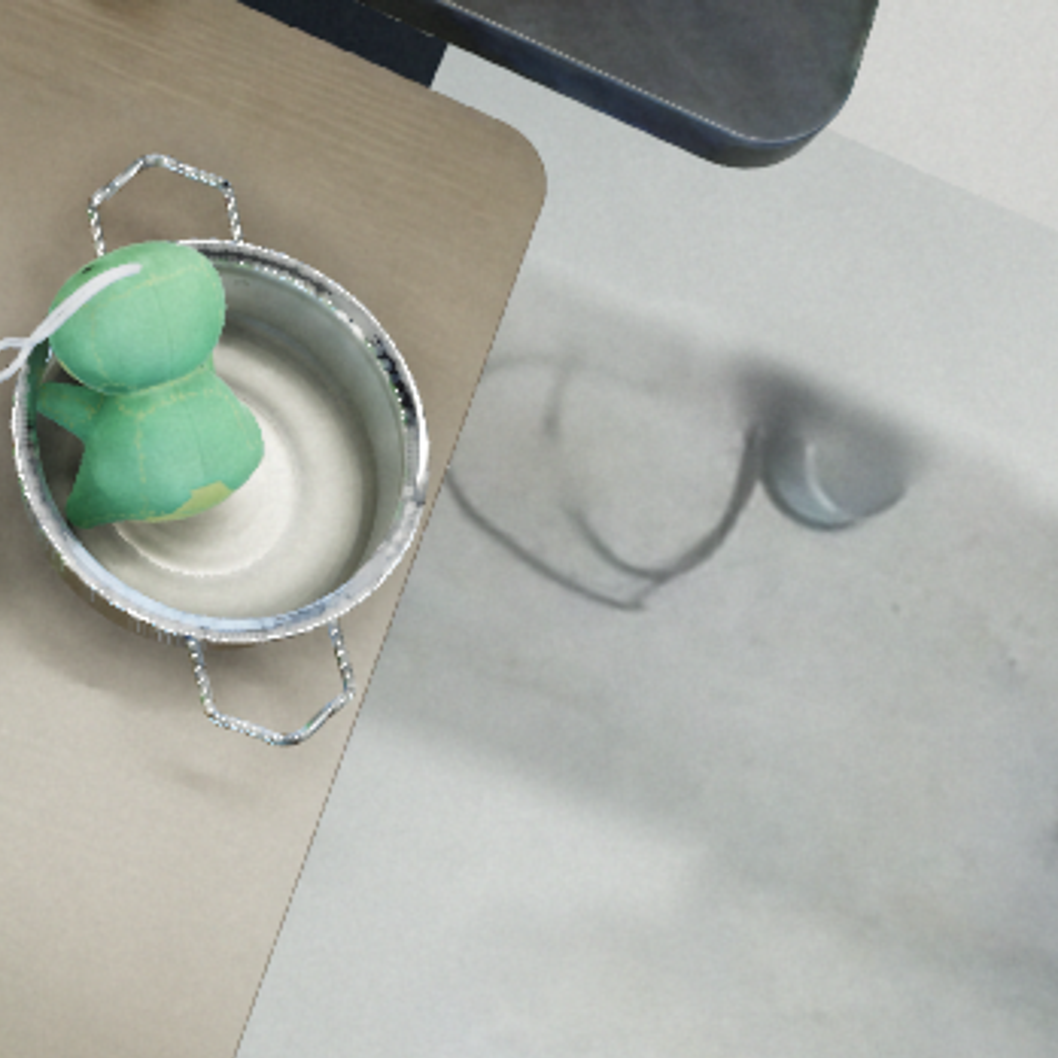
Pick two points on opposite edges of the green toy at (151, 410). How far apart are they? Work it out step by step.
True size ≈ 6.1 cm
Endpoints: (68, 279), (213, 507)
Apparent size = sqrt((213 - 68)^2 + (507 - 279)^2) = 270 px
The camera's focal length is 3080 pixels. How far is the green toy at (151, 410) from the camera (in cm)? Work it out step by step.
Distance = focal length * true size / apparent size = 3080 * 6.1 / 270 = 69.6 cm
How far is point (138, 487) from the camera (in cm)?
70.1
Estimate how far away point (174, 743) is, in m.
0.72
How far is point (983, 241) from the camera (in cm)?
165.6
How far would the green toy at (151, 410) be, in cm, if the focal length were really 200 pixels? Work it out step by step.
Distance = focal length * true size / apparent size = 200 * 6.1 / 270 = 4.5 cm
